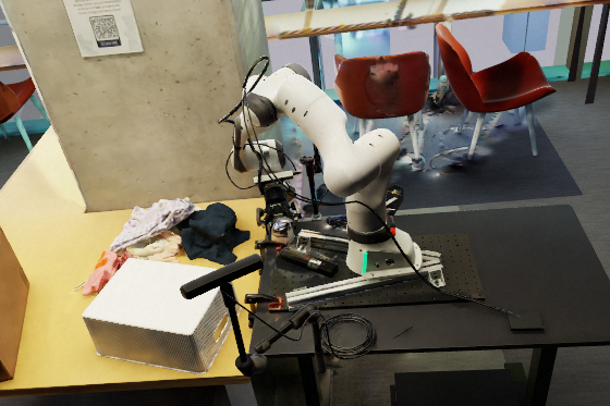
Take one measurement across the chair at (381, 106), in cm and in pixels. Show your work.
True size ~ 48.9 cm
Endpoints: (343, 106), (423, 106)
Size in the image = 423 - 343 = 80 px
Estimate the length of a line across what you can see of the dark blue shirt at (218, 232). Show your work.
True size ~ 22.1 cm
Endpoints: (187, 256), (237, 219)
Size in the image = sqrt((237 - 187)**2 + (256 - 219)**2) = 62 px
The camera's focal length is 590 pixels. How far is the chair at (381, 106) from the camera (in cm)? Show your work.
Distance = focal length * true size / size in the image = 590 * 48.9 / 80 = 360.6 cm
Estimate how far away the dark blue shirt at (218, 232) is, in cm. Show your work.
Distance = focal length * true size / size in the image = 590 * 22.1 / 62 = 210.3 cm
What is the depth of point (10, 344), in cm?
178.7
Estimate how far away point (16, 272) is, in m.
1.991
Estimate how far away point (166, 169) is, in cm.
230.0
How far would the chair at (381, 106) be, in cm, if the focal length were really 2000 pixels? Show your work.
Distance = focal length * true size / size in the image = 2000 * 48.9 / 80 = 1222.5 cm
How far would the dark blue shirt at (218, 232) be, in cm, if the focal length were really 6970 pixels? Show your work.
Distance = focal length * true size / size in the image = 6970 * 22.1 / 62 = 2484.5 cm
